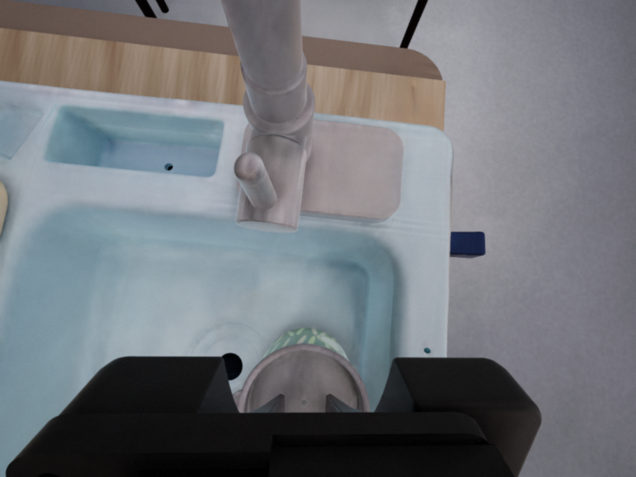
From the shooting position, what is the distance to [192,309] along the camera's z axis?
0.647 feet

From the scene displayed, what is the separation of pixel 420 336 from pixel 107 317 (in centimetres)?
20.6

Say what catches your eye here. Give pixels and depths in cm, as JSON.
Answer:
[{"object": "gray faucet spout", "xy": [283, 95], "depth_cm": 9.0}, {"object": "gray faucet knob", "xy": [264, 184], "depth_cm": 8.2}, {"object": "blue clamp", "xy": [466, 246], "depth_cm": 19.7}]

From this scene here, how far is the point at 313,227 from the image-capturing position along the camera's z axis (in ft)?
0.519

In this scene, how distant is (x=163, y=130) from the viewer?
17.8 centimetres

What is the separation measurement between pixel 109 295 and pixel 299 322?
5.29 inches

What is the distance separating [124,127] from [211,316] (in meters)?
0.137

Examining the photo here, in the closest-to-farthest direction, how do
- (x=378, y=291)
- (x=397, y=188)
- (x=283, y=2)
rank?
1. (x=283, y=2)
2. (x=397, y=188)
3. (x=378, y=291)

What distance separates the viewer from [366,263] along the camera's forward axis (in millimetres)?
192

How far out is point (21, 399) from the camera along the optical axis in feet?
0.502

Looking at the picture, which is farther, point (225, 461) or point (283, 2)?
point (283, 2)

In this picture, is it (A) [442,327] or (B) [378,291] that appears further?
(B) [378,291]

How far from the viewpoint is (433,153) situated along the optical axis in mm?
162

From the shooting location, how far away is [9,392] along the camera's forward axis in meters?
0.148

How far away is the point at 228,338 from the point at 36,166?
150 millimetres

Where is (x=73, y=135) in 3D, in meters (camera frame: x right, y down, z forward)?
(-0.149, -0.063, 0.170)

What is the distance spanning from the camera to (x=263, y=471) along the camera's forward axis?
0.037 meters

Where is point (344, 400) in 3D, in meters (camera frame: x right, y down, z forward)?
(0.014, 0.086, 0.149)
